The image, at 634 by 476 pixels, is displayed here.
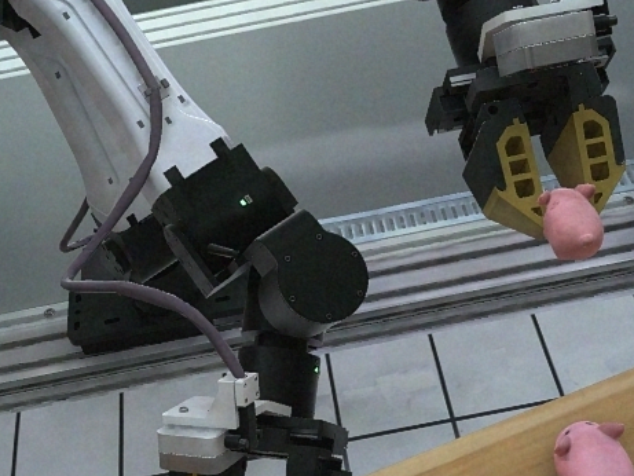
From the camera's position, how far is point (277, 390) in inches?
24.94

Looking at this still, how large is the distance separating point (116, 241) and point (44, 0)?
26.2 cm

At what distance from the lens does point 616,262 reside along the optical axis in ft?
3.154

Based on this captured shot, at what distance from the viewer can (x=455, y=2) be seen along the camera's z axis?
585 mm

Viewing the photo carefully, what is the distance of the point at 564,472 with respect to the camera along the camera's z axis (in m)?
0.438

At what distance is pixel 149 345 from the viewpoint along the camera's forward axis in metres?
0.967

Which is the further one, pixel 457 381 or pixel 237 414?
pixel 457 381

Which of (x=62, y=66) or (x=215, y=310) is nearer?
(x=62, y=66)

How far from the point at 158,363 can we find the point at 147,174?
37.3 cm

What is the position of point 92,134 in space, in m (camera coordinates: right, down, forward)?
(-0.180, -0.083, 0.784)

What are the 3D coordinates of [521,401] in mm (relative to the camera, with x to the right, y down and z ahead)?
(182, 145, 868)

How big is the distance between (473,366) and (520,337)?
55mm

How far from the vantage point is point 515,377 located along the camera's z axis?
0.885 m

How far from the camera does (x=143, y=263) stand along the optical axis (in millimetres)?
850

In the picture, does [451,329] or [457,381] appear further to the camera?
[451,329]

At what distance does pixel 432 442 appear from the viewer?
852mm

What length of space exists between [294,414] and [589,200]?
0.771ft
